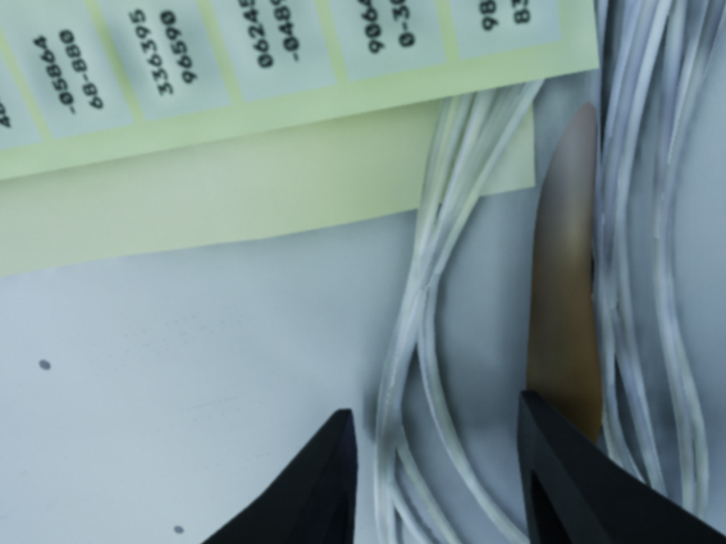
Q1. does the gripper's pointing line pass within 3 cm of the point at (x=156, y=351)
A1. nope

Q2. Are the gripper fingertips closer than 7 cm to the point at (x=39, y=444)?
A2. nope

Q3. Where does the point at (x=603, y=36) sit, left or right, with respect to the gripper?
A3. right

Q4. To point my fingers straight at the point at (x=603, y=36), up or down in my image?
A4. up

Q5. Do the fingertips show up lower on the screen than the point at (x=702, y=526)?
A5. nope

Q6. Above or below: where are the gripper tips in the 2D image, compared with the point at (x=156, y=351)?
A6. below

